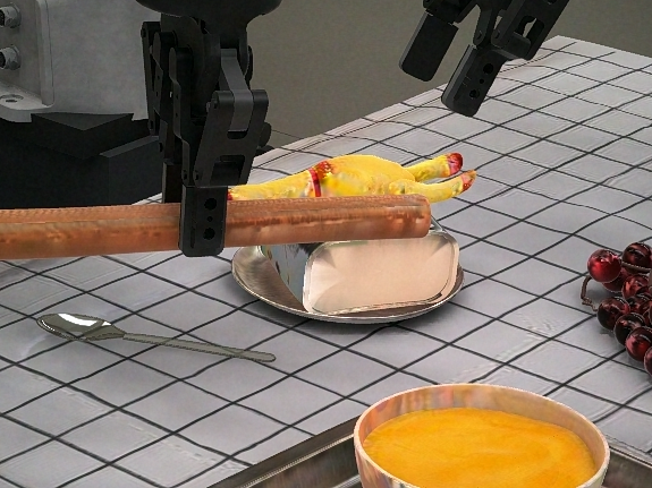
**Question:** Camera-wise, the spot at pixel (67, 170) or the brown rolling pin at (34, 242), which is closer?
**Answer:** the brown rolling pin at (34, 242)

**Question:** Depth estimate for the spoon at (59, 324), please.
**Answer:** 1.26 metres

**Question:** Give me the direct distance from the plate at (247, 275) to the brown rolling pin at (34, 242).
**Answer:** 0.25 metres

